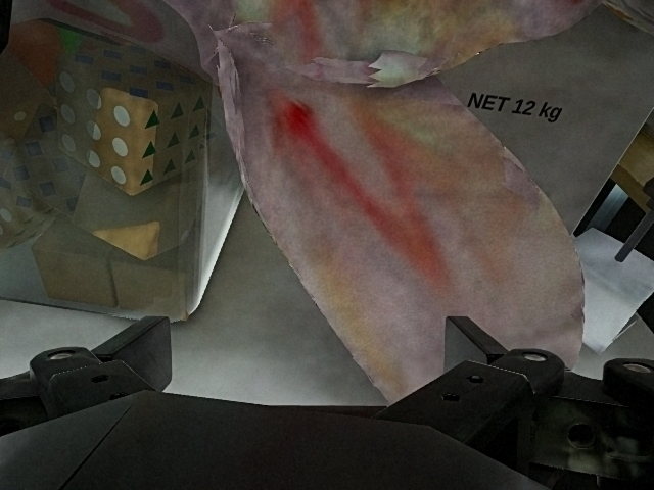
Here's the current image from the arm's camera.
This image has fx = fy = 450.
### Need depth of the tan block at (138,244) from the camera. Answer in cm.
Roughly 27.9 cm.

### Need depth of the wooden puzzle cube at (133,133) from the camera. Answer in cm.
Roughly 22.1 cm.

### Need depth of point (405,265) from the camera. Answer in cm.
Roughly 25.0 cm.

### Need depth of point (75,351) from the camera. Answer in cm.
Roughly 9.8 cm.

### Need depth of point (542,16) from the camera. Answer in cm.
Roughly 17.5 cm.

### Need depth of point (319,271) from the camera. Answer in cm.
Roughly 24.5 cm.

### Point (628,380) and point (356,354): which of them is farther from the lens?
Point (356,354) is deeper.

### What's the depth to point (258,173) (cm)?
It's 21.9 cm away.

